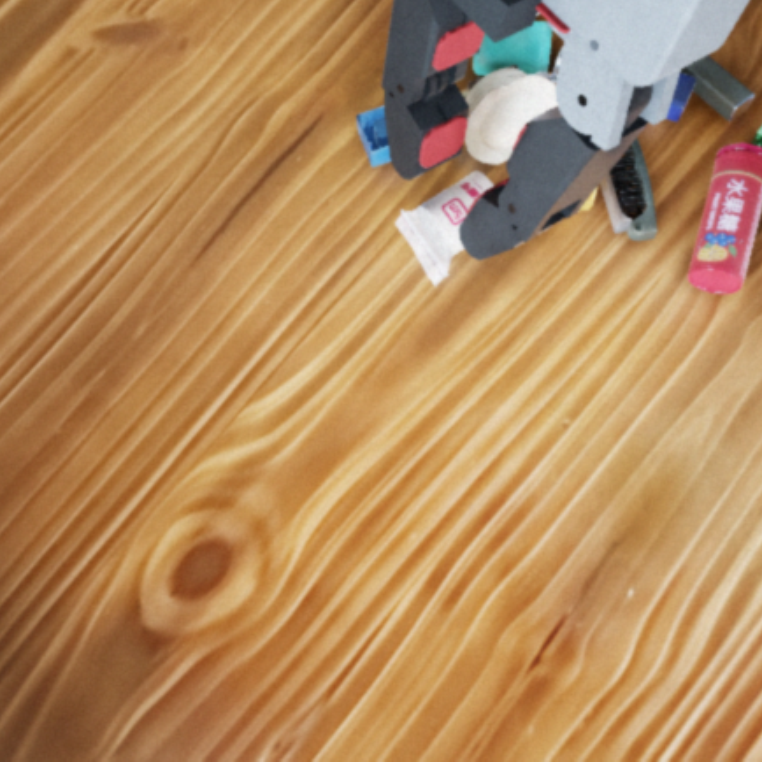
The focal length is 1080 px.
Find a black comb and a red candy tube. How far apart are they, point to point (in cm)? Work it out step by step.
Black comb: at (611, 194), depth ~ 68.6 cm
Red candy tube: at (722, 237), depth ~ 64.9 cm
Gap across the image ~ 6.3 cm
Depth gap = 68.6 - 64.9 = 3.7 cm
Straight-line distance = sqrt(gap across the image**2 + depth gap**2) = sqrt(6.3**2 + 3.7**2) = 7.3 cm
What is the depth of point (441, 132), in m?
0.64
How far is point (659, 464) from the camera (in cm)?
63.7
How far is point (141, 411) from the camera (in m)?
0.69
